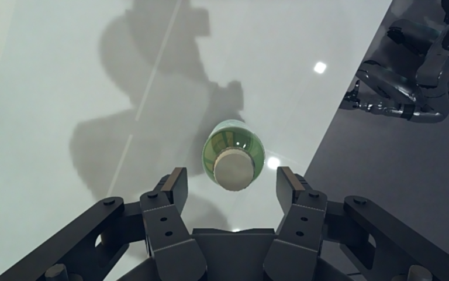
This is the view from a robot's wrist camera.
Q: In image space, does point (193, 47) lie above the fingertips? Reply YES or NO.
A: YES
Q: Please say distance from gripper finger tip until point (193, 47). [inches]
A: Approximately 8.5 in
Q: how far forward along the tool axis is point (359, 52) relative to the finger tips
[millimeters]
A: Approximately 178 mm
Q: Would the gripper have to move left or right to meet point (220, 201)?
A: Left
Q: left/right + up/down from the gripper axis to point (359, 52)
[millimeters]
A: Right 167 mm and up 101 mm
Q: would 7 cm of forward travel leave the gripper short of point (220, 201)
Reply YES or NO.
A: YES
